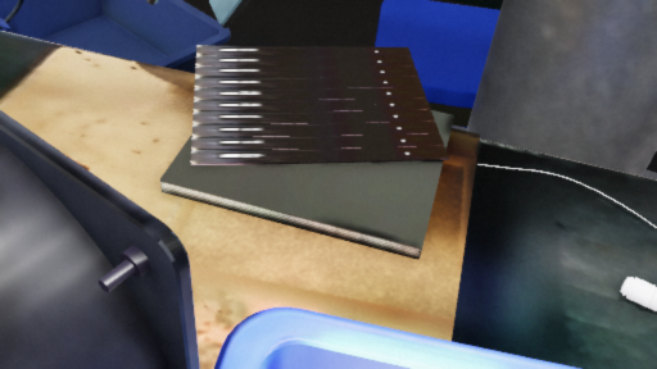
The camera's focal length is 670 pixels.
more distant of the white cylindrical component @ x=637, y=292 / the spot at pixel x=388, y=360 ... The white cylindrical component @ x=637, y=292.
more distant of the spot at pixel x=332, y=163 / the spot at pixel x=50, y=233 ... The spot at pixel x=332, y=163.
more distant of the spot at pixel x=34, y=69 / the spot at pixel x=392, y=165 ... The spot at pixel x=34, y=69.
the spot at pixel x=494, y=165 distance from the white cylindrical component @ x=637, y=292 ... 122 mm.
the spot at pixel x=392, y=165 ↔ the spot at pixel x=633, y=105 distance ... 193 mm.
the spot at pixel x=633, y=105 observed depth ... 479 mm.
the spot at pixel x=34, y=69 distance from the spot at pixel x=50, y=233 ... 350 mm.
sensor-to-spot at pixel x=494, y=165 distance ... 446 mm.
